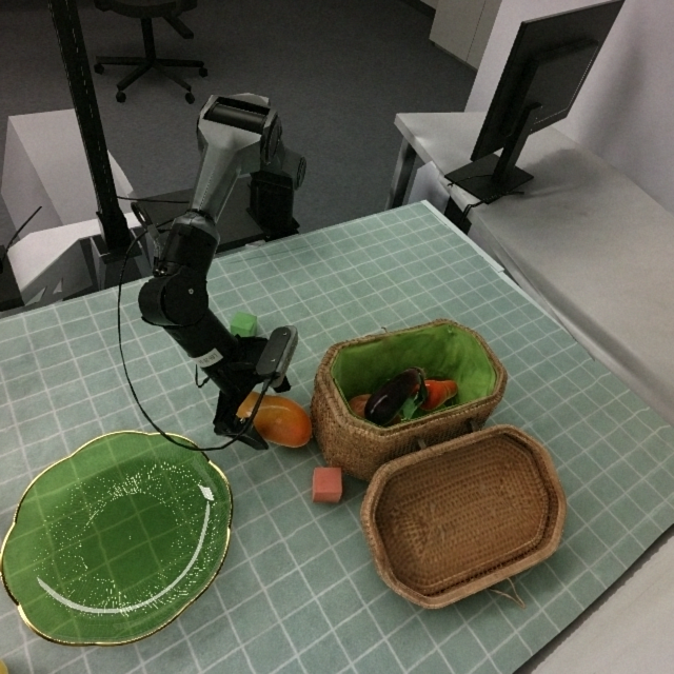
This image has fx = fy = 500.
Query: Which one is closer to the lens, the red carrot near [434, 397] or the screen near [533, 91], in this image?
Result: The red carrot.
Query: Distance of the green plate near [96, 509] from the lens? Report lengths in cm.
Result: 61.8 cm.
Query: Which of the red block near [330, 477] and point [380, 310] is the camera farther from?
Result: Point [380, 310].
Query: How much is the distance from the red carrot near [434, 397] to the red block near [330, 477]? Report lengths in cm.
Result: 17.8 cm.
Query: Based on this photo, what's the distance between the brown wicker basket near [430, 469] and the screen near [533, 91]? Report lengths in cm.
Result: 90.6 cm.
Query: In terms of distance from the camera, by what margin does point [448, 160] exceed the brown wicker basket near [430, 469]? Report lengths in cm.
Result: 68.0 cm.
